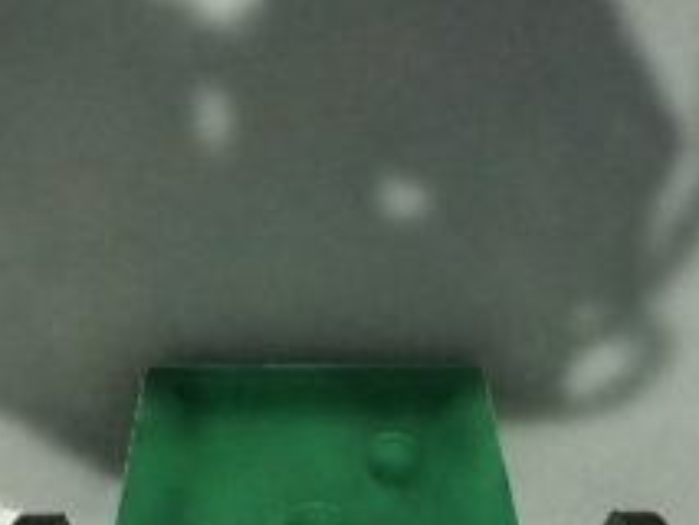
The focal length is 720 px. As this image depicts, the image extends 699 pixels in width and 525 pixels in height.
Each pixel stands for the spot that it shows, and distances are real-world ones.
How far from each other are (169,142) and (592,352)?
7.3 cm

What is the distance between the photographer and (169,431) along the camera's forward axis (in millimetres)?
106

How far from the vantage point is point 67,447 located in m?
0.13

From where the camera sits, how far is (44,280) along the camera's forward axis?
0.10 meters

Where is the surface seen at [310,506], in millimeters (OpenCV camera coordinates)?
(-6, 33, 98)

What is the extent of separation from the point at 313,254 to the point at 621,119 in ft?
0.14

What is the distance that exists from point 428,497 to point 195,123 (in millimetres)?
60

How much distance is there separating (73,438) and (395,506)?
63mm

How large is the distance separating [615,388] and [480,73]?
0.07 m

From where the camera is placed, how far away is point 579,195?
9.4 cm

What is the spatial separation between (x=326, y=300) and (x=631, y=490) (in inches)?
3.25

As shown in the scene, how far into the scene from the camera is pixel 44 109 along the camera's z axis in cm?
8.2

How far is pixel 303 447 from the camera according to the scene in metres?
0.11

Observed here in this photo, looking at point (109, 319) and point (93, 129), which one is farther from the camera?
point (109, 319)

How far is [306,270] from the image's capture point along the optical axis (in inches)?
4.00

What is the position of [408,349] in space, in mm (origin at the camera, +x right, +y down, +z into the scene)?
(9, 14, 114)

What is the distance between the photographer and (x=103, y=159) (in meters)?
0.09

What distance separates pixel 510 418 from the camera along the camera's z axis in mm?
128

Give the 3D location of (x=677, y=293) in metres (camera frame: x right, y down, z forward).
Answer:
(0.048, 0.005, 0.108)
